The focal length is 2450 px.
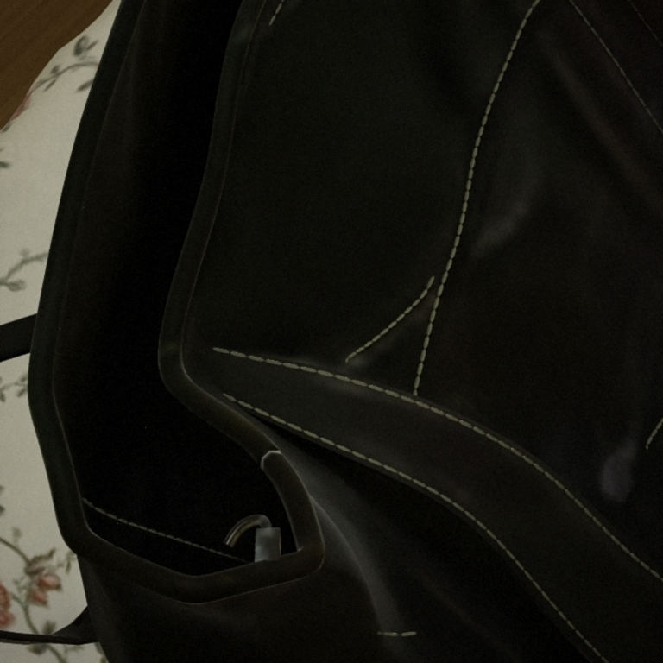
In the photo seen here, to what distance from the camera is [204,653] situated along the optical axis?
55.8 cm

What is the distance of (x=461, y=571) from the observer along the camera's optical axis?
25.64 inches

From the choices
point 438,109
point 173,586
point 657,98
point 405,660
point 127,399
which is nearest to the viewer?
point 173,586

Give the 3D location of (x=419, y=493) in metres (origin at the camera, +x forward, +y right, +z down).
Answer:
(0.625, 0.022, 0.041)

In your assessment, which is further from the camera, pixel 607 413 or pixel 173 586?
pixel 607 413

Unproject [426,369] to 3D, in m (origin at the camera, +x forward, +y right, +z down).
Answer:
(0.682, 0.027, 0.010)

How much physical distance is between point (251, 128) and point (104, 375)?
0.079 m

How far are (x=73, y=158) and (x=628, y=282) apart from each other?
0.822 feet

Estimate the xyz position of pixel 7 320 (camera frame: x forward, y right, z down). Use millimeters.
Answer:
(929, -123, -4)

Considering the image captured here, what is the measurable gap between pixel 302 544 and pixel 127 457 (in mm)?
165

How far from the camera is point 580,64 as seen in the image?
2.538ft

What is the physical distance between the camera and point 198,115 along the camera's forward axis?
72.9 cm

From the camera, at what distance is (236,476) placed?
822 mm

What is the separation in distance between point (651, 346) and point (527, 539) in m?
0.149

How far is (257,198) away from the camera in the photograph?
65.6 centimetres

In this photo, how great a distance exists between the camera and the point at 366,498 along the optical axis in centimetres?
63.0

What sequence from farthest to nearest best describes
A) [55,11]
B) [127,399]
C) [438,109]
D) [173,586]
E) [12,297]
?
1. [55,11]
2. [12,297]
3. [438,109]
4. [127,399]
5. [173,586]

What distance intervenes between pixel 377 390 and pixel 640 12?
23.3 centimetres

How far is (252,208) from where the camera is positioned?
65.3cm

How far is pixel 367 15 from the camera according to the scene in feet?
2.322

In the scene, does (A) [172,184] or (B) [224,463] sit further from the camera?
(B) [224,463]

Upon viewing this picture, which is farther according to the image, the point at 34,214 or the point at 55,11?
the point at 55,11

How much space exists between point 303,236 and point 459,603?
10.8 cm
